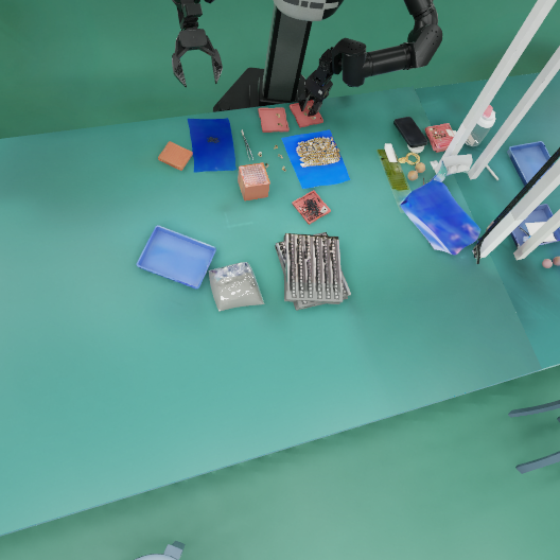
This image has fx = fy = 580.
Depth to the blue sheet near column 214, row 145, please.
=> Looks like 6.7 feet.
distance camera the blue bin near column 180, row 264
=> Close to 6.1 feet.
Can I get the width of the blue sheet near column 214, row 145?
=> roughly 0.5 feet
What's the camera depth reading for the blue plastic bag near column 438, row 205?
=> Close to 7.0 feet.
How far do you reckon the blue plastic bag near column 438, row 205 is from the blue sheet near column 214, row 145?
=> The distance is about 2.7 feet.
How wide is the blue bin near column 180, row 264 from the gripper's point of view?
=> 0.7 feet or so.
